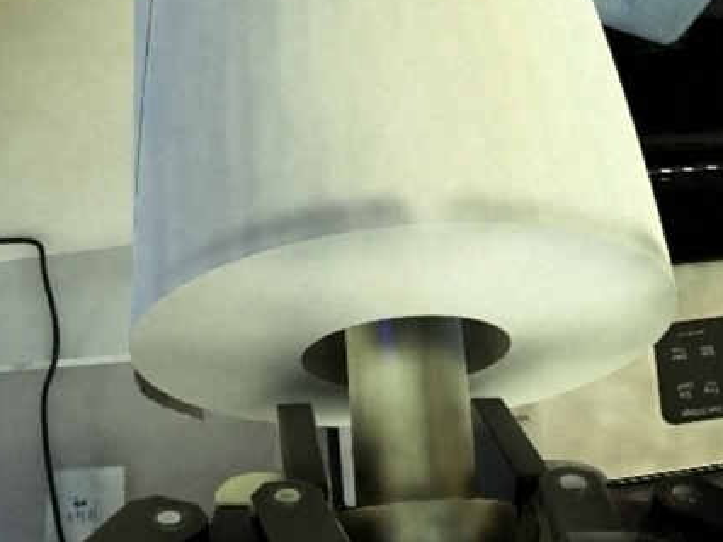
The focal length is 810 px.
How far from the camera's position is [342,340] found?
0.17 meters

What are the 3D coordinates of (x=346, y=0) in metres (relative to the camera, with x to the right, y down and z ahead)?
(-0.002, -0.043, 0.124)

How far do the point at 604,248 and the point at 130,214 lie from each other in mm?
630

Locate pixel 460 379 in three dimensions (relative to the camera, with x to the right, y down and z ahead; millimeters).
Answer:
(18, 19, 143)

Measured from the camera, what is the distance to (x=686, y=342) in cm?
58.5

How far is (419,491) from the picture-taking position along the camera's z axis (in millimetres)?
130

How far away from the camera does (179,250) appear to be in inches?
4.75

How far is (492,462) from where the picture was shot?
5.95 inches

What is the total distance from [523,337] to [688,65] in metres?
0.51

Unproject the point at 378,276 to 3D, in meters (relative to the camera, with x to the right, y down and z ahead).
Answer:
(0.003, 0.001, 0.120)

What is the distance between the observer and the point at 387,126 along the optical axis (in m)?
0.11

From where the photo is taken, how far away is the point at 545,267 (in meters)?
0.12

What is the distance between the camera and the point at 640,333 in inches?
5.98

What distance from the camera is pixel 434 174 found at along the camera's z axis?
11.0cm
